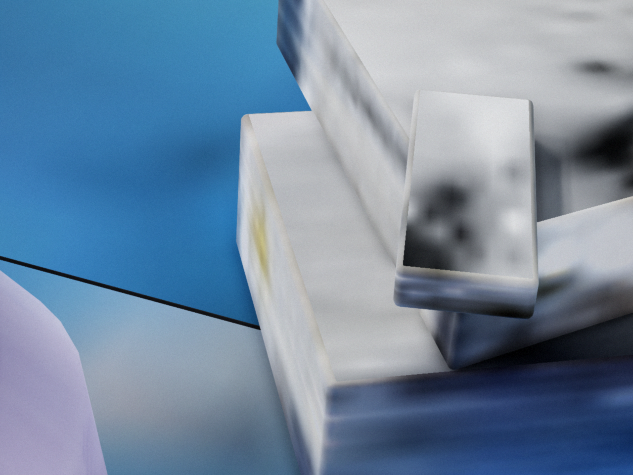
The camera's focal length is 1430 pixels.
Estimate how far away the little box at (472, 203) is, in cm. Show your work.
Actual size: about 3.2 cm
Edges: (403, 197), (536, 210)
Size in pixels = sqrt((536 - 403)^2 + (210 - 197)^2) = 134 px
Depth = focal length * actual size / size in pixels = 1430 * 3.2 / 134 = 34.1 cm
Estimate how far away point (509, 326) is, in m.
0.378
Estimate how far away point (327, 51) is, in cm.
45.6
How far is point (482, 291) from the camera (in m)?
0.326
